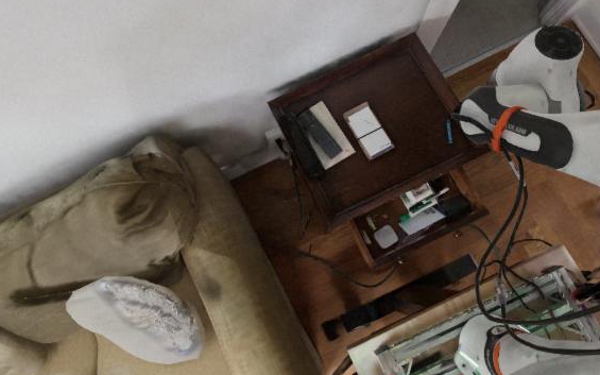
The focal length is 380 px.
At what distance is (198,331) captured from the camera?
1.066 meters

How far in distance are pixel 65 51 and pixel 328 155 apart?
0.687 metres

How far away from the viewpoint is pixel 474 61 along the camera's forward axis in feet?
6.140

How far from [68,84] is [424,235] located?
1.017 metres

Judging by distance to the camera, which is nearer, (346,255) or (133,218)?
(133,218)

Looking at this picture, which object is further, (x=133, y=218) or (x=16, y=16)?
(x=133, y=218)

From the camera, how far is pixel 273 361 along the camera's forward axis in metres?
0.965

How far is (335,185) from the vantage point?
3.641 feet

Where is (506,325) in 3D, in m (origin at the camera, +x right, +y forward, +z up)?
(0.253, 0.482, -0.170)

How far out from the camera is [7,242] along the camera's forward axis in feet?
3.020

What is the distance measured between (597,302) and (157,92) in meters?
1.174

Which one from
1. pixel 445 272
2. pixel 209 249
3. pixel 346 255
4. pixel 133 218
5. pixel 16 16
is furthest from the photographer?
pixel 346 255

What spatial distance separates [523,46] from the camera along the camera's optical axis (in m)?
0.641

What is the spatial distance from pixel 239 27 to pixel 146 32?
0.673ft

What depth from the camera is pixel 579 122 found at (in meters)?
0.476

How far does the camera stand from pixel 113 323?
0.902m

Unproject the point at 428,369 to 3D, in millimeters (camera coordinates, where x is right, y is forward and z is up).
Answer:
(305, 925, -433)
